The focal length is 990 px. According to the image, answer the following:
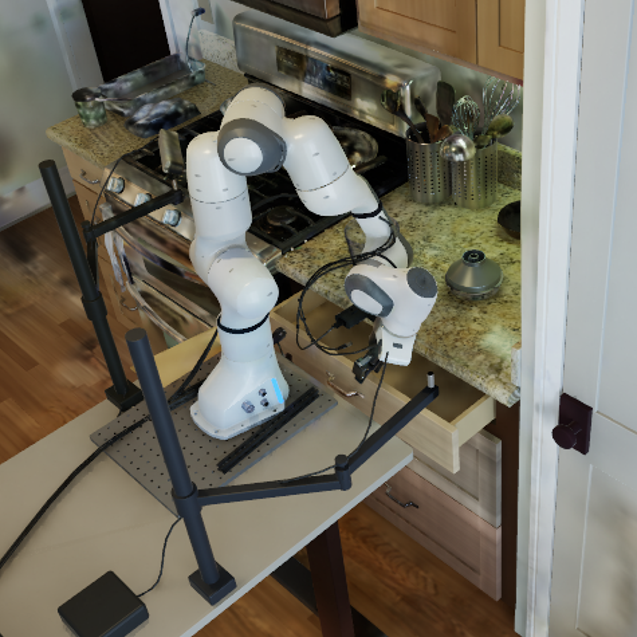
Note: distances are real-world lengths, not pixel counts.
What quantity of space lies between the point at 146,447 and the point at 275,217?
82.6cm

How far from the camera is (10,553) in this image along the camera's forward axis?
1938 mm

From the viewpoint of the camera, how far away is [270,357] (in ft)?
6.929

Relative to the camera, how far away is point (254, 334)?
2.042m

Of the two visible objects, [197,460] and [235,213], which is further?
[197,460]

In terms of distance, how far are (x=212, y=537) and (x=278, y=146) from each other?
30.07 inches

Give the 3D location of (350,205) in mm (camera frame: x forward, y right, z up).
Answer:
(1849, 60, 210)

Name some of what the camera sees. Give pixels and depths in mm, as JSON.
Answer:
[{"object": "drawer", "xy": [448, 535], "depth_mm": 2606}, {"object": "stove cooktop", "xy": [318, 228], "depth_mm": 2599}, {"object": "jar", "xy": [85, 102], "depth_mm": 3168}, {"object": "silver utensil holder", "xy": [488, 164], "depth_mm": 2528}, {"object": "grey lid", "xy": [464, 283], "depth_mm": 2287}, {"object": "tray", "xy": [158, 74], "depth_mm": 3451}]

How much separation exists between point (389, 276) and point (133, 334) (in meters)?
0.631

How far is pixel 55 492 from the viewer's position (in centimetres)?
204.7

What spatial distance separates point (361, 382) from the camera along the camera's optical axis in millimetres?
2172

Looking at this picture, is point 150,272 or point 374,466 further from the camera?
point 150,272

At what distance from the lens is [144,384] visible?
1497 mm

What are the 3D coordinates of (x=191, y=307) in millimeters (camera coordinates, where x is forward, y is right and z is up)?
(2955, -378, 31)

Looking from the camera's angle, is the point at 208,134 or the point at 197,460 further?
the point at 197,460

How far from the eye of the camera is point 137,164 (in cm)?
296.6

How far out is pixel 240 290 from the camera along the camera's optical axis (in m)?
1.902

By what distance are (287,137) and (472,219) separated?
0.932 metres
